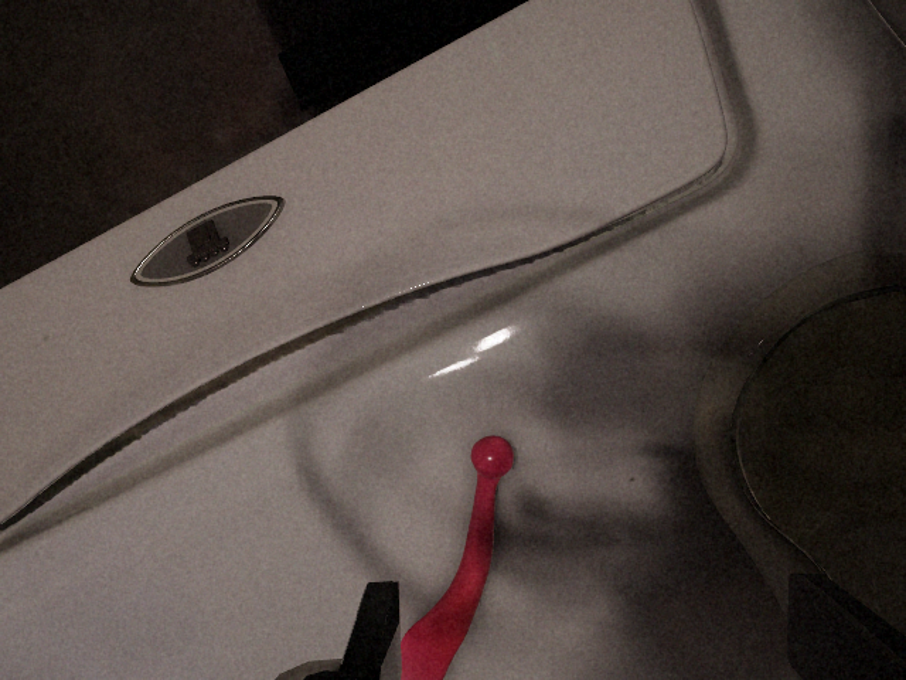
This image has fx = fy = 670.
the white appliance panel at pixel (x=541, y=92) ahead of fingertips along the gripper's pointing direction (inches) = 8
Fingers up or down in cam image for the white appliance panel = up
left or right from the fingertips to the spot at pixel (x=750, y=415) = right
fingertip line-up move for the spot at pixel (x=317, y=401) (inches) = 4 left, then 1 up
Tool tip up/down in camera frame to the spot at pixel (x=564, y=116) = up
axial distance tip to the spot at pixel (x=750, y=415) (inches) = 6
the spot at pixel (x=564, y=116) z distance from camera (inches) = 13
